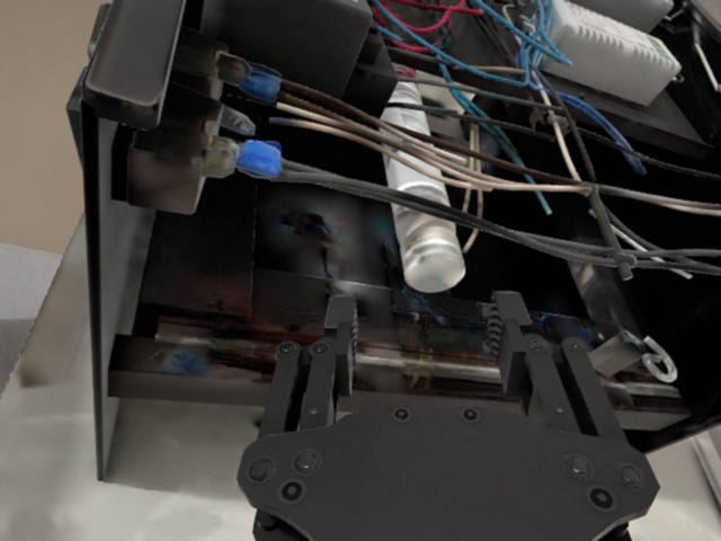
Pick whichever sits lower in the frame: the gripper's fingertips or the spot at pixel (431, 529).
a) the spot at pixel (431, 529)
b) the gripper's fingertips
a

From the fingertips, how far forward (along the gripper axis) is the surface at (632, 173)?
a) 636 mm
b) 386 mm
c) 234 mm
c

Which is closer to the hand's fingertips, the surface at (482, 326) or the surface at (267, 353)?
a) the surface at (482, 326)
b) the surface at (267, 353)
b

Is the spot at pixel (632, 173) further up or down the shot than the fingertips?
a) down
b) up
b

